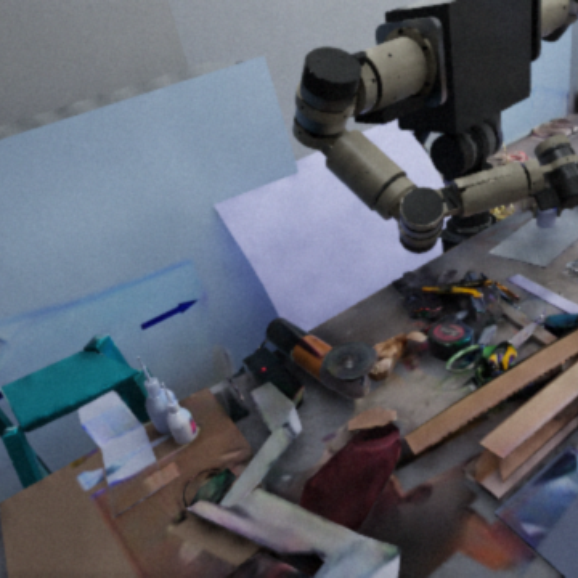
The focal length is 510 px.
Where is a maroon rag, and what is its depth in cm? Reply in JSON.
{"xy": [350, 476], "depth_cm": 74.0}
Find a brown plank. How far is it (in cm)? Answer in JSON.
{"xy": [548, 405], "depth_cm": 74.0}
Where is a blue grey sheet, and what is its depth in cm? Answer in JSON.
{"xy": [556, 508], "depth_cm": 65.3}
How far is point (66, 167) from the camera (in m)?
1.564
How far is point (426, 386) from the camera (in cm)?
89.3
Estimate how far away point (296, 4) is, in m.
2.295
